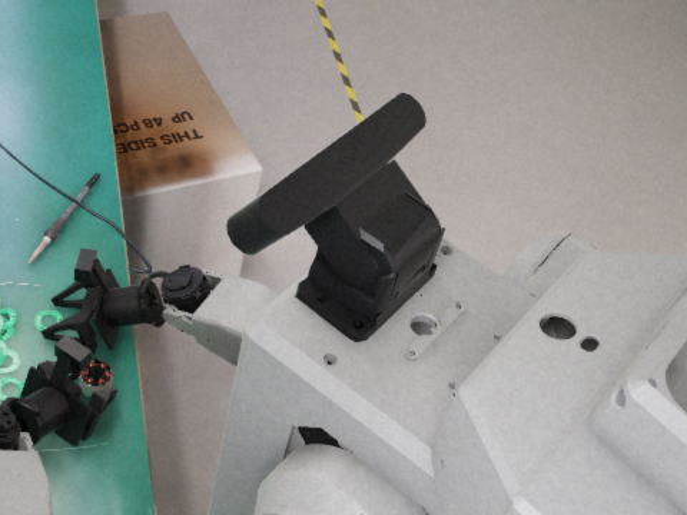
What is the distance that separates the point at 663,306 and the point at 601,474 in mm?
146

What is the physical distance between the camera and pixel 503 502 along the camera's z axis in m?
0.595

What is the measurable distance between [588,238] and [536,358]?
2.433 meters

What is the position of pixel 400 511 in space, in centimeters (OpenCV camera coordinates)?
(3.8, 16.9, 71.2)

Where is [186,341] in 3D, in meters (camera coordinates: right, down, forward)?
(-0.370, 0.198, 2.507)

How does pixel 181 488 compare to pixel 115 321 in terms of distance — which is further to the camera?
pixel 181 488

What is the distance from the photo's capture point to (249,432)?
0.804m

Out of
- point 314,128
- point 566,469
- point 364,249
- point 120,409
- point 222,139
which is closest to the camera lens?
point 566,469

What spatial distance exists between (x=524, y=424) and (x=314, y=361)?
0.162 meters

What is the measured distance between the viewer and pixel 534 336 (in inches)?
26.51

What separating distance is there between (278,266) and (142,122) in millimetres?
554

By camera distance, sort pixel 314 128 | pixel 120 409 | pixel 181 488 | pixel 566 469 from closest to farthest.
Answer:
pixel 566 469 → pixel 120 409 → pixel 181 488 → pixel 314 128

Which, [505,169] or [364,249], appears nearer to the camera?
[364,249]

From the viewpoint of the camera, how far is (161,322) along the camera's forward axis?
1531 mm

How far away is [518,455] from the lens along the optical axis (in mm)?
602

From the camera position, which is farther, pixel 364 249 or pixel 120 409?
pixel 120 409

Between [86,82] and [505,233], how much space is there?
4.617ft

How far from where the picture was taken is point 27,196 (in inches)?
67.61

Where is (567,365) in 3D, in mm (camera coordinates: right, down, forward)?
(137, 66, 656)

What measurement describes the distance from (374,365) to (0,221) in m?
1.108

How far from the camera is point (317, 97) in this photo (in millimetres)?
3209

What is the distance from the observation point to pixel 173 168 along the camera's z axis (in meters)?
2.305

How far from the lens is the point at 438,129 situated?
321.9 cm
